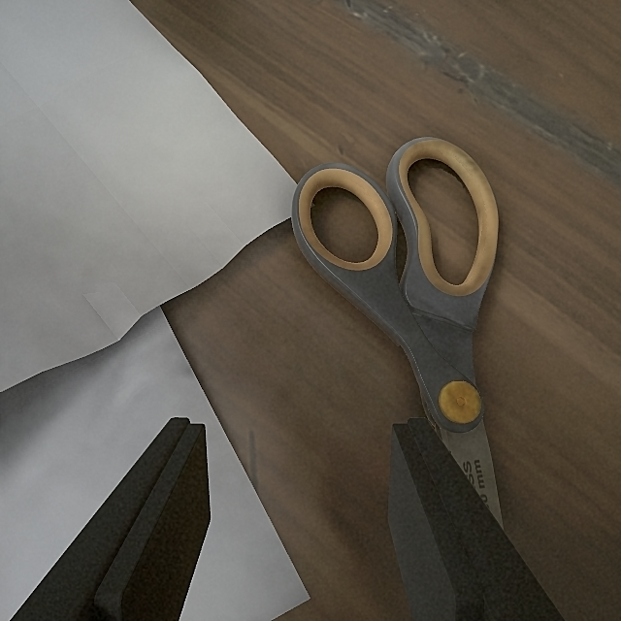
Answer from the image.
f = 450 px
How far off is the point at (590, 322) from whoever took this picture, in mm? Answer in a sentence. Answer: The range from the camera to the point at (590, 322) is 177 mm.
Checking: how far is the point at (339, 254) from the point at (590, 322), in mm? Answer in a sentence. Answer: The distance separating the point at (339, 254) and the point at (590, 322) is roughly 103 mm.
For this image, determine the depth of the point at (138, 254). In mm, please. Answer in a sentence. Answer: The camera depth at the point at (138, 254) is 179 mm.
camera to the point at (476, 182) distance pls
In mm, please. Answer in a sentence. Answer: The z-distance from the camera to the point at (476, 182) is 182 mm.
